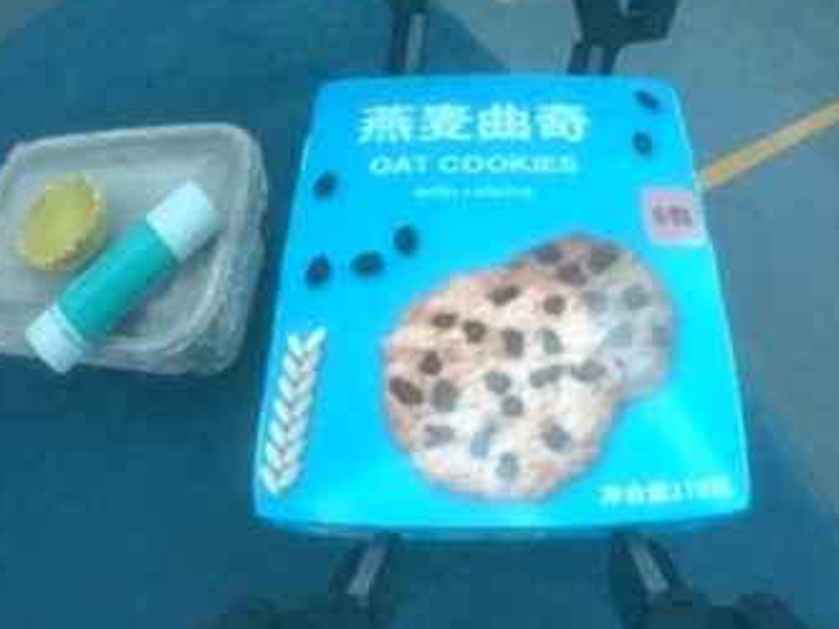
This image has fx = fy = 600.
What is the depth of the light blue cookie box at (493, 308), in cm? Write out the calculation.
Real size ≈ 13.1 cm
Endpoints: (277, 308), (722, 308)
Size in the image = 722 - 277 = 445 px
Depth = focal length · real size / size in the image = 600 · 13.1 / 445 = 17.7 cm
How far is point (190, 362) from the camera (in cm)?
22.1
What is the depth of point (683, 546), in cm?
24.3
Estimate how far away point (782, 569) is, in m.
0.235
